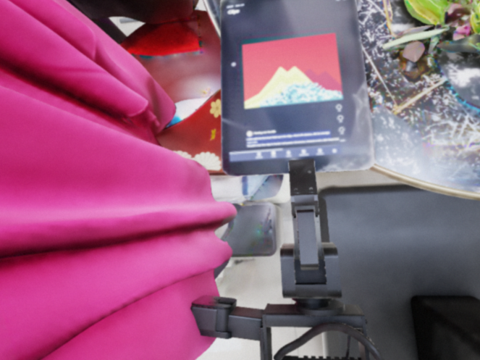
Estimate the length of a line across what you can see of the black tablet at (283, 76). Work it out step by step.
Physical span ≈ 17.2 cm
Endpoints: (220, 80), (365, 72)
Apparent span = √((365 − 220)² + (80 − 72)²) = 145 px
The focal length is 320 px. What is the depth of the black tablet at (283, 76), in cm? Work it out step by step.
Distance = focal length × physical span / apparent span = 320 × 17.2 / 145 = 38.0 cm
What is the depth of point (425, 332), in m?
0.68
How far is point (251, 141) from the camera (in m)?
0.37
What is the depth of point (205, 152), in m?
0.61
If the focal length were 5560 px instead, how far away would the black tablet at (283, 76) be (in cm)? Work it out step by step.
Distance = focal length × physical span / apparent span = 5560 × 17.2 / 145 = 659.5 cm
